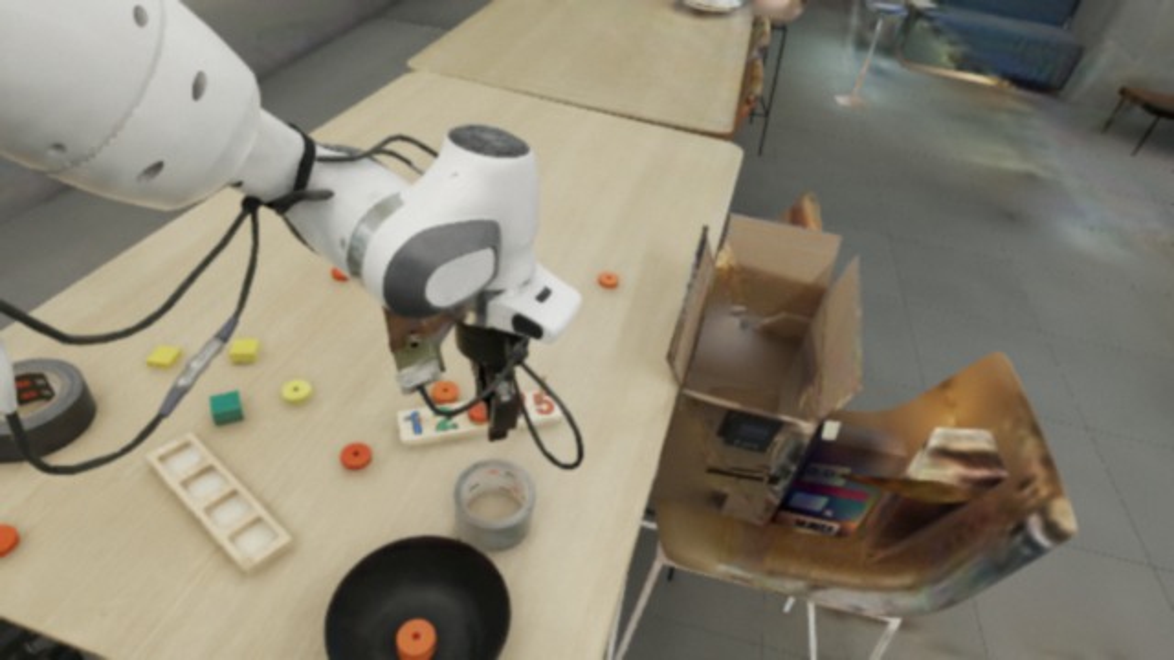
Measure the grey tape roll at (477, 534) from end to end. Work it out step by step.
Real size ≈ 10.6 cm
Opposite edges: (494, 458), (494, 551)
Size in pixels = 551 - 458 = 93 px
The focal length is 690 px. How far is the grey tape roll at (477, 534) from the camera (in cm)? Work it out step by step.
Depth = focal length · real size / size in pixels = 690 · 10.6 / 93 = 78.6 cm
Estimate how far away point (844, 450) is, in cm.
104.1
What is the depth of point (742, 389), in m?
1.403
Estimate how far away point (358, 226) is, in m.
0.536
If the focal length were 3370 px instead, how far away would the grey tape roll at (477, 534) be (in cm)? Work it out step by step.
Depth = focal length · real size / size in pixels = 3370 · 10.6 / 93 = 384.1 cm
